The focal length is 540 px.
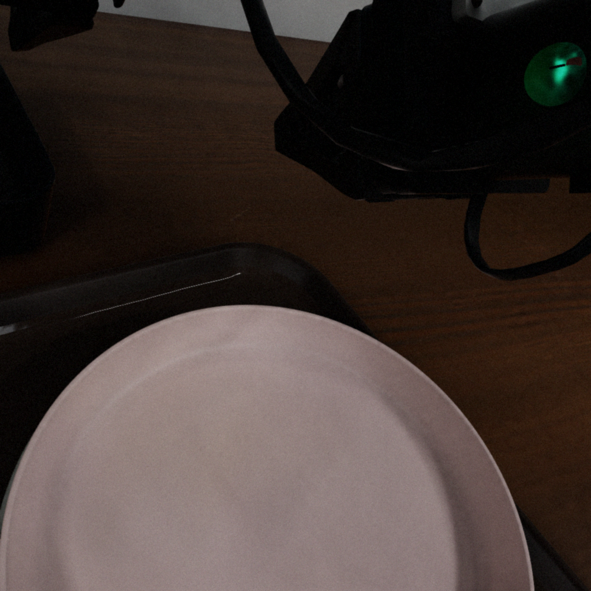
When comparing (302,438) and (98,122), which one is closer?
(302,438)

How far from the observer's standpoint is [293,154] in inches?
9.74

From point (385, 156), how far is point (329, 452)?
144 millimetres

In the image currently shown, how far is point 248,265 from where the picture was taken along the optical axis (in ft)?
1.03

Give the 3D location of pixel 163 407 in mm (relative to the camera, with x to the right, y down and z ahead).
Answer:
(-55, 46, 223)

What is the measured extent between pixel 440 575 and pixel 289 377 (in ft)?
0.33

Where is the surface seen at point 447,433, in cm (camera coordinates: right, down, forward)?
(6.9, 6.2, 24.3)

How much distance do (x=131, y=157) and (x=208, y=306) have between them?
141 mm

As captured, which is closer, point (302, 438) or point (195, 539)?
point (195, 539)

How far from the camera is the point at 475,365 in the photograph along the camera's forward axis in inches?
12.87

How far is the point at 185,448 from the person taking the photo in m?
0.21

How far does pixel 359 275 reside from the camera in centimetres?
35.3

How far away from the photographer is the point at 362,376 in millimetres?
261

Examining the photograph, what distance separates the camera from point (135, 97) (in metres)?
0.42

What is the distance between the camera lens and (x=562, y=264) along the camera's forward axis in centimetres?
18.2

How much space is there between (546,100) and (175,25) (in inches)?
18.52

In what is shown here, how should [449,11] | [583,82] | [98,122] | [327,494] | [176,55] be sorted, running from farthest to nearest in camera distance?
[176,55], [98,122], [327,494], [449,11], [583,82]

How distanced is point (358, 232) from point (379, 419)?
0.17 m

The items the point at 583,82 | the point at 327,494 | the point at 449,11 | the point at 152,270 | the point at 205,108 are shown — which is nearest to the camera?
the point at 583,82

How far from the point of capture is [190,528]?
19.3 centimetres

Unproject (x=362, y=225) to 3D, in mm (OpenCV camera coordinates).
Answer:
(49, -51, 392)

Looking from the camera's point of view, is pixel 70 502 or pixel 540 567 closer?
pixel 70 502

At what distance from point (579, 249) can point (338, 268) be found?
0.19 metres
